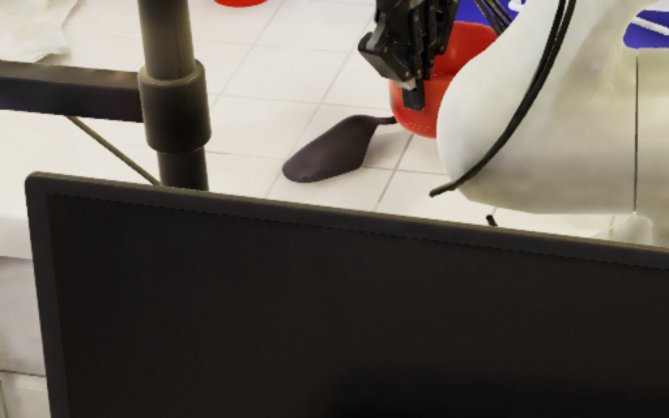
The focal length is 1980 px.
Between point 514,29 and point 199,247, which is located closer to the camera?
point 199,247

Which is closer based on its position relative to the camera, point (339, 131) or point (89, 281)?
point (89, 281)

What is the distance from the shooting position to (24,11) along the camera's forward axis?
227.5 centimetres

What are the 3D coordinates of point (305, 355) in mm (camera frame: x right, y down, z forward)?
(-16, 78, 1048)

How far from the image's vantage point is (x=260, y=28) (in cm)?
221.0

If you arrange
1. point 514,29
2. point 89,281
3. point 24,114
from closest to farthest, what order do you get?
point 89,281, point 514,29, point 24,114

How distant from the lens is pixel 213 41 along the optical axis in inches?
86.35

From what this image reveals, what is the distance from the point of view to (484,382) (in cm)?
102.6

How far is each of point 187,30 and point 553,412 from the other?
0.984 ft

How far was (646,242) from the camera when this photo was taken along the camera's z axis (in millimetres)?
1310

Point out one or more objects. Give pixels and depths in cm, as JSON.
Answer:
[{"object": "black cooking utensil", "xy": [332, 157], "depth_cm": 193.5}]

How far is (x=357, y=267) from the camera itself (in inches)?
39.96

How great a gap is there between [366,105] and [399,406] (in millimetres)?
1024

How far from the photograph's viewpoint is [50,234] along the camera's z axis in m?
1.056

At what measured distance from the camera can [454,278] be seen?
1003mm

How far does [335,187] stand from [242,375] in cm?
86.5

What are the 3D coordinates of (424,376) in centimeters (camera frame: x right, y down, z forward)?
(4.7, 8.8, 103.5)

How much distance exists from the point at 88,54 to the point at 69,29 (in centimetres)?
6.9
